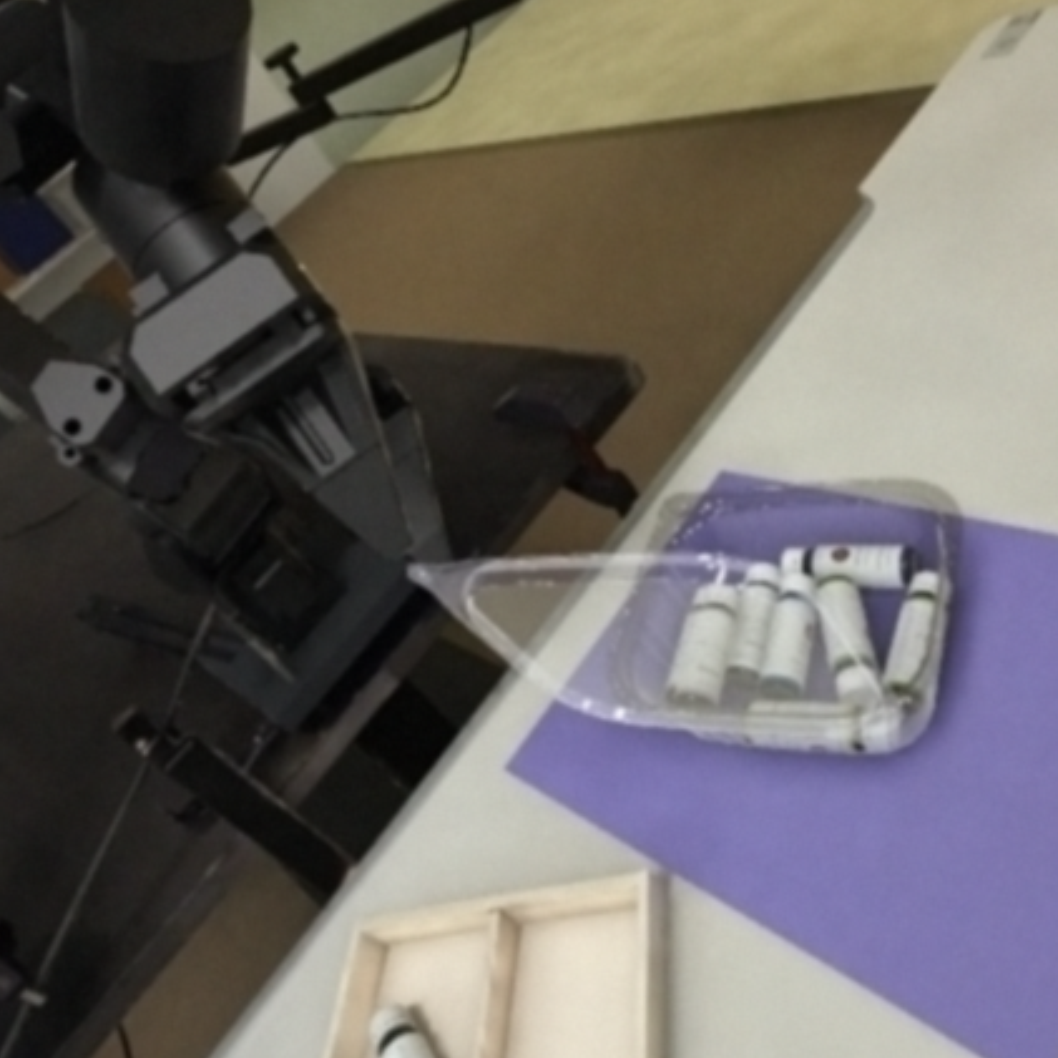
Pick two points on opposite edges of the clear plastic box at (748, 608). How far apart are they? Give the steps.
True size ≈ 24.0 cm
Opposite edges: (444, 604), (954, 612)
Apparent size = √((954 - 444)² + (612 - 604)²) = 510 px
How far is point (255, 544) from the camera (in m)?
0.677
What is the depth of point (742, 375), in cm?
78.5
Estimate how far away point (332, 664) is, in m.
0.676
